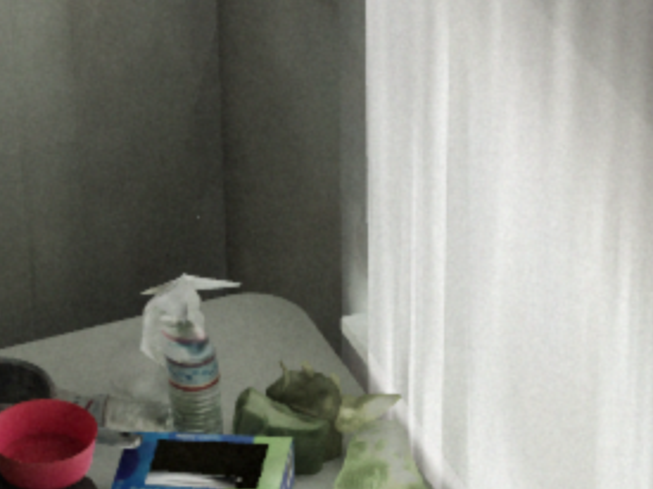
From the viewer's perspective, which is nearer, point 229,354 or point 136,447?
point 136,447

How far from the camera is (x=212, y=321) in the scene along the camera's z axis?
461.9 cm

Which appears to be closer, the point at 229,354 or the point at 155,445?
the point at 155,445

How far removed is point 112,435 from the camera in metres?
4.25

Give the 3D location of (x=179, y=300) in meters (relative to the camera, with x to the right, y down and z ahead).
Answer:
(-0.171, 0.065, 4.258)

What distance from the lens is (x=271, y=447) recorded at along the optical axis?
4.26m

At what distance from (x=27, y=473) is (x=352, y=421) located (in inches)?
20.03

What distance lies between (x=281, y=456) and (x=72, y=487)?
0.33 metres

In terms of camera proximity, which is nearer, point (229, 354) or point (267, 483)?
point (267, 483)

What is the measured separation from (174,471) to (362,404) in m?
0.23

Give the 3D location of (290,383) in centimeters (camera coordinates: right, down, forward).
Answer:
(-4.2, 16.5, 434.3)

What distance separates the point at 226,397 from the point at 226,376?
0.147 feet

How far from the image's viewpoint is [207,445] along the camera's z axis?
4.30m

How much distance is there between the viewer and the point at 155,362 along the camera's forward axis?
14.837 ft

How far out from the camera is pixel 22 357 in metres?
4.56

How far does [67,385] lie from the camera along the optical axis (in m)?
4.51

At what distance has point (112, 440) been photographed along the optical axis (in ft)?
13.92

